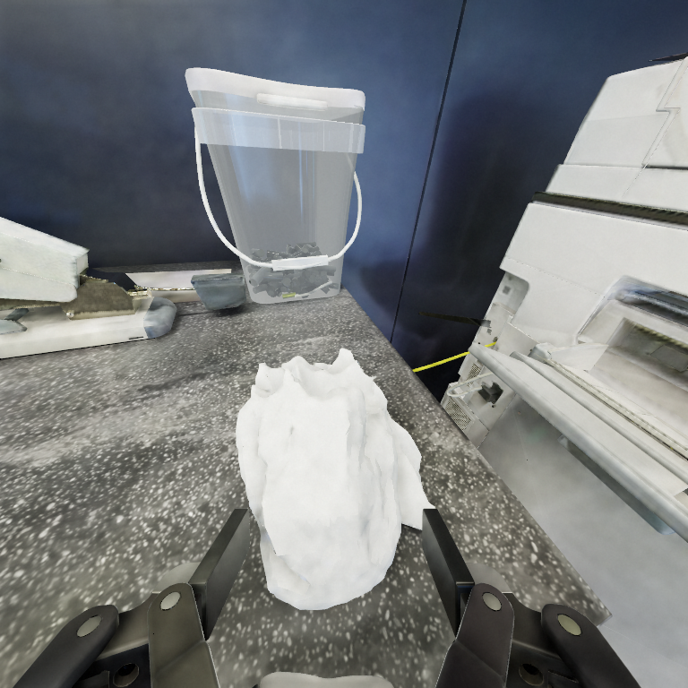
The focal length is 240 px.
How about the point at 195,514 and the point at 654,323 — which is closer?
the point at 195,514

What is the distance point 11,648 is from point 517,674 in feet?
0.718

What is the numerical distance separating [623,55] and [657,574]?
1034 mm

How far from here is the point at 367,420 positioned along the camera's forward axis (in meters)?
0.159

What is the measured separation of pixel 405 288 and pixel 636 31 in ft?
2.370

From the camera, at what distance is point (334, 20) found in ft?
1.264

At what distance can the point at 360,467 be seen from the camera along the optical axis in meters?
0.124

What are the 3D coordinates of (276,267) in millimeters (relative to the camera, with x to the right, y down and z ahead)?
(-94, -106, 339)

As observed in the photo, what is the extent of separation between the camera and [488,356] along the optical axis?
0.679 ft

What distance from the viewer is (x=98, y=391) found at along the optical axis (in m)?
0.237

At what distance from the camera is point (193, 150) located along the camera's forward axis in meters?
0.418

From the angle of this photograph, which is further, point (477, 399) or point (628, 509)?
point (477, 399)

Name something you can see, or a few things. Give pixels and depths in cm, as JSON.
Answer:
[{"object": "stapler", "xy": [43, 261], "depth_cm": 24.6}, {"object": "clear plastic bucket", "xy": [267, 161], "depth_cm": 26.9}, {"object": "crumpled white paper", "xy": [364, 474], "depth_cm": 12.4}]

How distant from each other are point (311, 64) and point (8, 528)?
64.9cm

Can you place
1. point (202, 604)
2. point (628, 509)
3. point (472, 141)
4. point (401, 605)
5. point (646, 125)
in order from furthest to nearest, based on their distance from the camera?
point (472, 141)
point (628, 509)
point (646, 125)
point (401, 605)
point (202, 604)

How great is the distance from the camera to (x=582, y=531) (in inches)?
17.36

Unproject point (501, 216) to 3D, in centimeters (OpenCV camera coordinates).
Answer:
(45.5, -37.0, 70.8)

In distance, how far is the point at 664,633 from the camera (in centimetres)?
35.9
